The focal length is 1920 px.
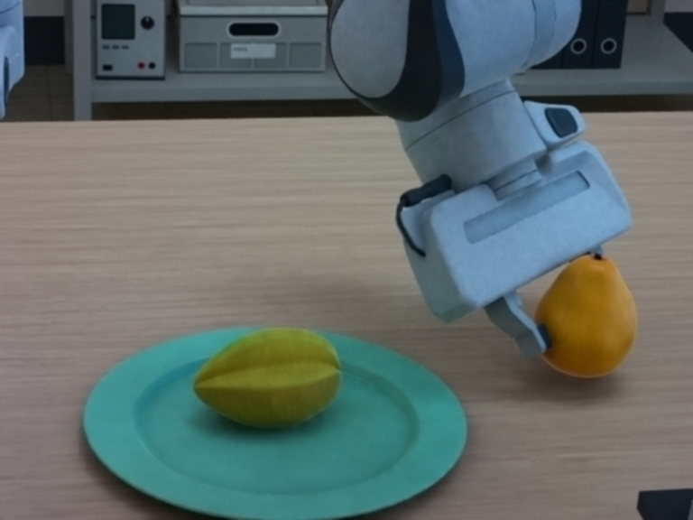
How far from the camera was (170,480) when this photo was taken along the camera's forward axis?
3.819ft

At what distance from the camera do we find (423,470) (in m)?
1.188

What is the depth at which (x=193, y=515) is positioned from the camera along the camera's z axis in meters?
1.156

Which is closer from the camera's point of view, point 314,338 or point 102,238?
point 314,338

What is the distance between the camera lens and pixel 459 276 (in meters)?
1.253

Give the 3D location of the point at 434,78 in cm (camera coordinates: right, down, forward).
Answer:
(5.4, -11.2, 118.0)

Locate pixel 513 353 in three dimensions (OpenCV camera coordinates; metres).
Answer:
(0.119, 0.067, 1.366)

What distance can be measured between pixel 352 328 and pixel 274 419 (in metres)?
0.179

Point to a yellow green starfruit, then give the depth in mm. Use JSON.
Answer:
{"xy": [277, 361], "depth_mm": 1230}

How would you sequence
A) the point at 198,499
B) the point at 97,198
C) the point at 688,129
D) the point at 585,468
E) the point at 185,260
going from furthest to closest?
the point at 688,129 > the point at 97,198 > the point at 185,260 > the point at 585,468 > the point at 198,499

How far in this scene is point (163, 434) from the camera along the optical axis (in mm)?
1229

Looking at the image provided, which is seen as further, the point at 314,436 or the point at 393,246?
the point at 393,246

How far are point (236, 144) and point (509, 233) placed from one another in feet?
1.504

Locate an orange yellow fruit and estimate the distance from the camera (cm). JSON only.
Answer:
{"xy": [591, 348], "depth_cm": 128.8}

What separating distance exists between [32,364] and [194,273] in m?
0.184

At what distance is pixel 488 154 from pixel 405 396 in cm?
17.2

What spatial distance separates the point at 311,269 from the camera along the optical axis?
147.5cm

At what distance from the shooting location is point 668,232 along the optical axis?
5.158 ft

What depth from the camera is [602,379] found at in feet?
4.386
